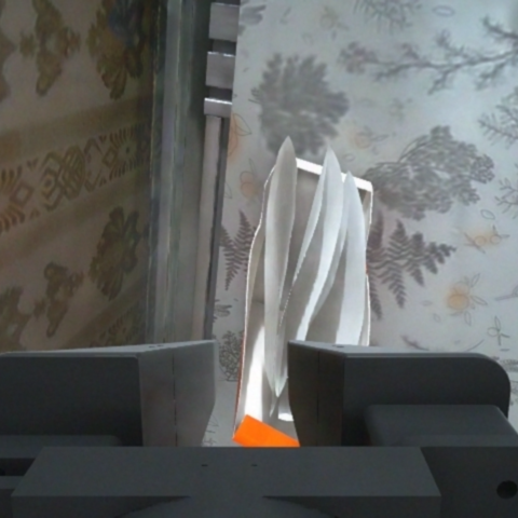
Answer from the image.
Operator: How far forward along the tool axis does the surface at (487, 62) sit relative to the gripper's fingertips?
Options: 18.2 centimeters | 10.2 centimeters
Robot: 18.2 centimeters
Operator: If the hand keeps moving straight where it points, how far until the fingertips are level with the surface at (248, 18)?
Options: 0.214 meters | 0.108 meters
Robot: 0.214 meters
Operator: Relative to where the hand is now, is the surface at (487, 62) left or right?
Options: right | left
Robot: right
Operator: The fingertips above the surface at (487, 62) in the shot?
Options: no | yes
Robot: no
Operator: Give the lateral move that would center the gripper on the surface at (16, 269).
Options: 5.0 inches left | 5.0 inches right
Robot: 5.0 inches left
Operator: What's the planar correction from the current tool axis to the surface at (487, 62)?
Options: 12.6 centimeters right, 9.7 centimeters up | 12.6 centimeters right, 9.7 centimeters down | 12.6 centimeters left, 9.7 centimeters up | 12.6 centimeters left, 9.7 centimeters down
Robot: 12.6 centimeters right, 9.7 centimeters up
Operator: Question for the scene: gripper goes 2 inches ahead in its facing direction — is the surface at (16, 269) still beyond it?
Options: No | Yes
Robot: Yes
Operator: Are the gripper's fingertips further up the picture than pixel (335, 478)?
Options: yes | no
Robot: yes
